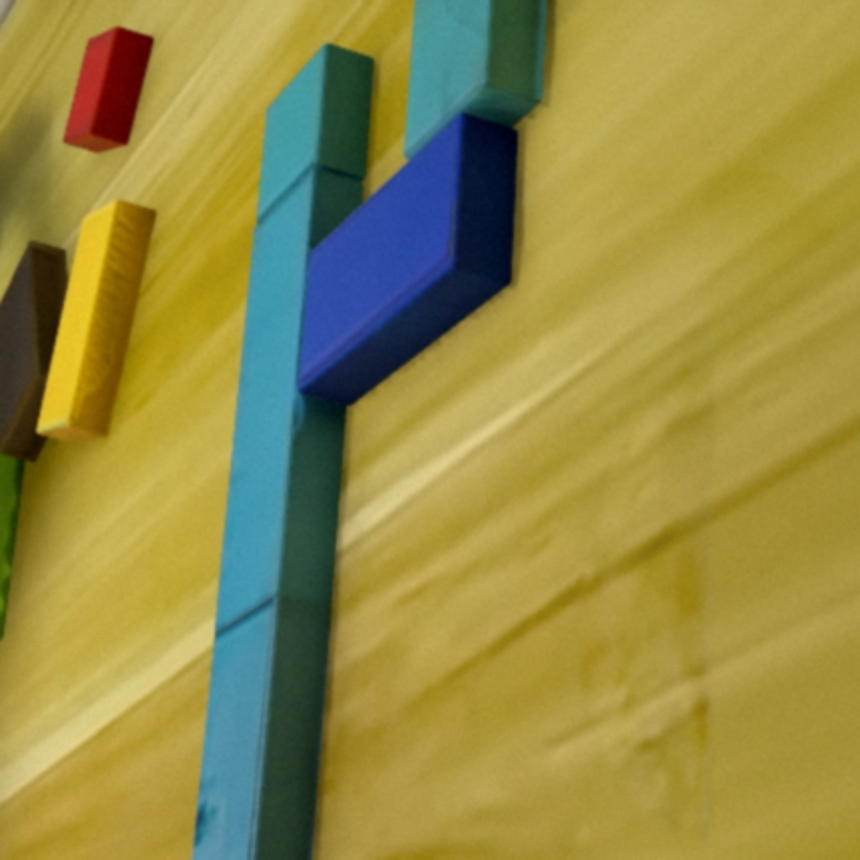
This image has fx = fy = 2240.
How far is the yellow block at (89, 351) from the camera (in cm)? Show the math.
True size ≈ 6.2 cm
Opposite edges: (70, 441), (123, 201)
Apparent size = √((123 - 70)² + (441 - 201)²) = 246 px
Distance from the camera = focal length · true size / apparent size = 2240 · 6.2 / 246 = 56.5 cm
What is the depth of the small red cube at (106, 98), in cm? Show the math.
True size ≈ 3.6 cm
Opposite edges: (93, 150), (124, 28)
Apparent size = √((124 - 93)² + (150 - 28)²) = 126 px
Distance from the camera = focal length · true size / apparent size = 2240 · 3.6 / 126 = 64.0 cm
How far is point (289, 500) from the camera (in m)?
0.406
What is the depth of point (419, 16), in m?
0.401
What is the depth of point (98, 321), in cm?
55.7
